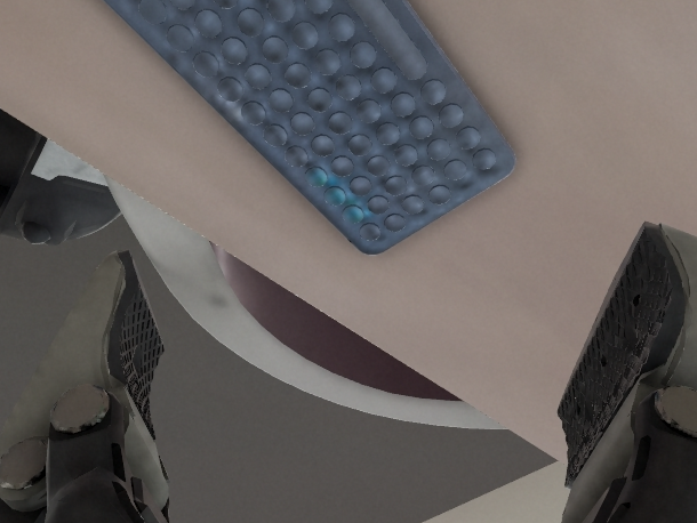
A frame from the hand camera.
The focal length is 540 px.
Seen from the camera, which is farther off, the blue keyboard at [354, 96] or point [662, 369]?
Answer:
The blue keyboard at [354, 96].
how about point [285, 321], is it farther than 330 mm from the camera
Write 1 for yes and 0 for no.
Answer:
1
Is point [439, 159] further back in the scene than point [658, 299]? Write 1 for yes and 0 for no.
Answer:
1
Where along the depth axis is point [26, 217], counting from the camera, in mm?
Answer:
866 mm.
